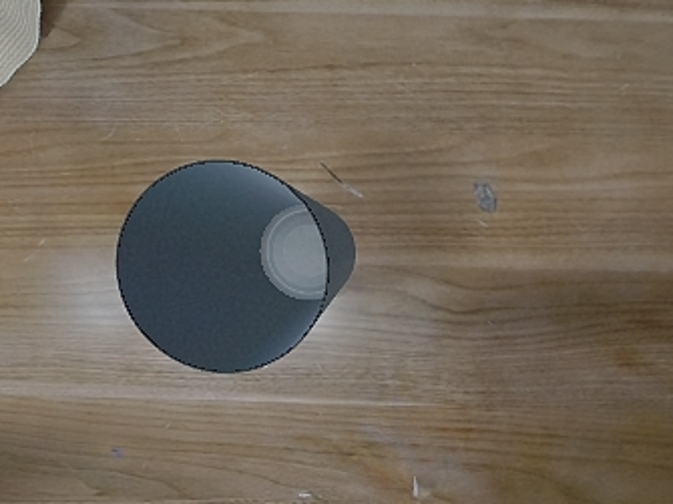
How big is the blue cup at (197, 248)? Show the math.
Real size ~ 11.2 cm
Edges: (132, 205), (313, 325)
Apparent size = sqrt((313 - 132)**2 + (325 - 205)**2) = 217 px
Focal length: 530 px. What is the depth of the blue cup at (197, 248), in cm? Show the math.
Distance = focal length * real size / apparent size = 530 * 11.2 / 217 = 27.4 cm
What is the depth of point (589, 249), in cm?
38.9
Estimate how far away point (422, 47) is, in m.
0.38
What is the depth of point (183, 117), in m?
0.38
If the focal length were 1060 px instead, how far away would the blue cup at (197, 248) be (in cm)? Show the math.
Distance = focal length * real size / apparent size = 1060 * 11.2 / 217 = 54.7 cm
